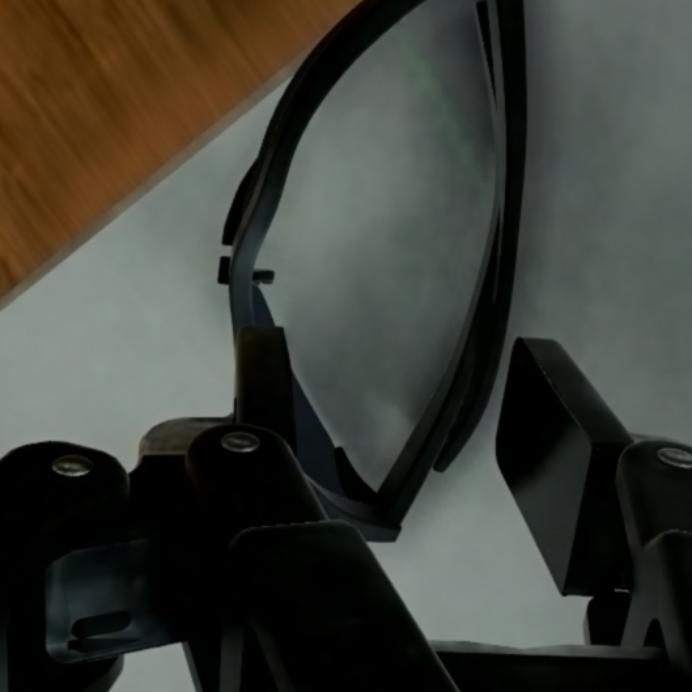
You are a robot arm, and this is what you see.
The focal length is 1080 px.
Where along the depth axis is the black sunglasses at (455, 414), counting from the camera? About 24.3 centimeters.
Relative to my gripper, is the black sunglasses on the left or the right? Right.
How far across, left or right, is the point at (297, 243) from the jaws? Left 0.8 centimeters.
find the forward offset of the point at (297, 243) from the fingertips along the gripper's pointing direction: About 9.6 centimeters.
